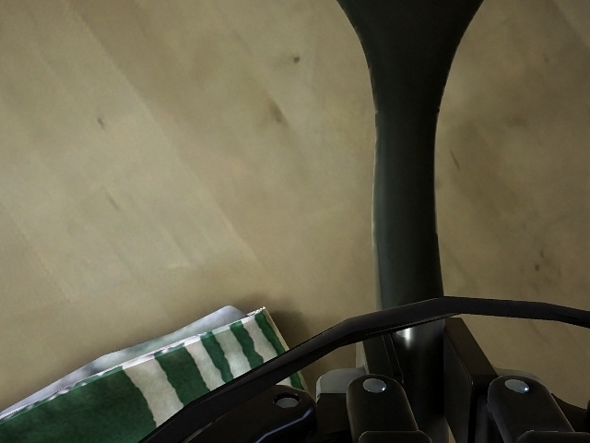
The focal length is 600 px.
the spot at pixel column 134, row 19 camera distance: 26.7 centimetres.
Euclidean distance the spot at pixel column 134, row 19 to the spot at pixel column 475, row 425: 22.0 centimetres.
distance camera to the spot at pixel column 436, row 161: 27.4 centimetres.
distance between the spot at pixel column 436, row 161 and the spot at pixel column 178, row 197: 11.7 centimetres.
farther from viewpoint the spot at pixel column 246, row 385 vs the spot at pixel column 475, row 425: The spot at pixel column 475, row 425.
